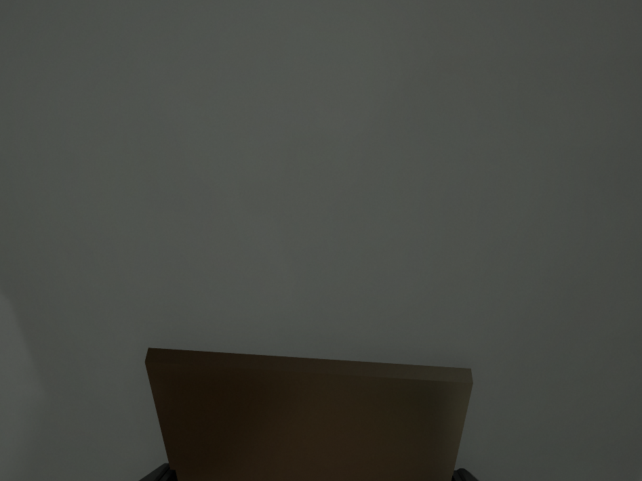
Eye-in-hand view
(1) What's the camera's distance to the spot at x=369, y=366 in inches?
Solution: 4.8
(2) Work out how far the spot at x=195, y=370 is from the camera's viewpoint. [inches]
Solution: 4.8
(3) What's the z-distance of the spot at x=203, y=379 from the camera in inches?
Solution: 4.8
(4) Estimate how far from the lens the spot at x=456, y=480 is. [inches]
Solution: 5.2
